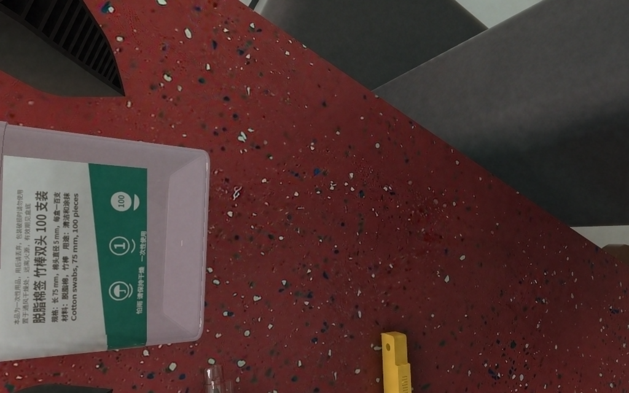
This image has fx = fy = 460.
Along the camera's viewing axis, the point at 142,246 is 14.6 centimeters out.
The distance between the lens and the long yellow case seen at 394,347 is 25.4 centimeters.
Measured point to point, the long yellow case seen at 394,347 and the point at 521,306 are 11.9 centimeters apart.
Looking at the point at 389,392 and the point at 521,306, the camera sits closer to the point at 389,392.
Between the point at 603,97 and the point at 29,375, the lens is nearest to the point at 29,375.
